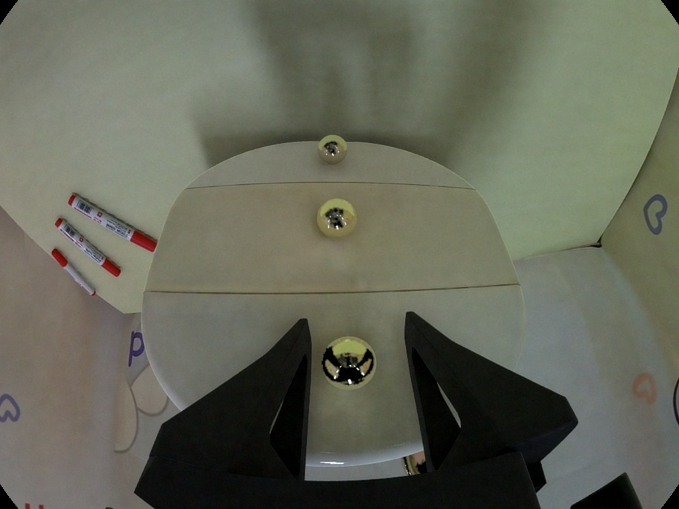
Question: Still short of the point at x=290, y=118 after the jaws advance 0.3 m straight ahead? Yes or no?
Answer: No

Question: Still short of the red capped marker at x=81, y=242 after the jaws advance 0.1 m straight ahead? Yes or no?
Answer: Yes

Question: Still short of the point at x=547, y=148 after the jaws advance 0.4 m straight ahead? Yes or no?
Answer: No

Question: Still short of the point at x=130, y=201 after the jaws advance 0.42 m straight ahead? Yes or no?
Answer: No

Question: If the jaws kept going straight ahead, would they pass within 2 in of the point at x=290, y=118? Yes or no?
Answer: No

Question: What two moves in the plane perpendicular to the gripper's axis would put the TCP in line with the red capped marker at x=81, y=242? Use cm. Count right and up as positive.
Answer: (-38.6, -4.0)

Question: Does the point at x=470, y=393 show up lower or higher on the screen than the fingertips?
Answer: Lower

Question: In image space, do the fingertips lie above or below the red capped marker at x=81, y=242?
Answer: Below

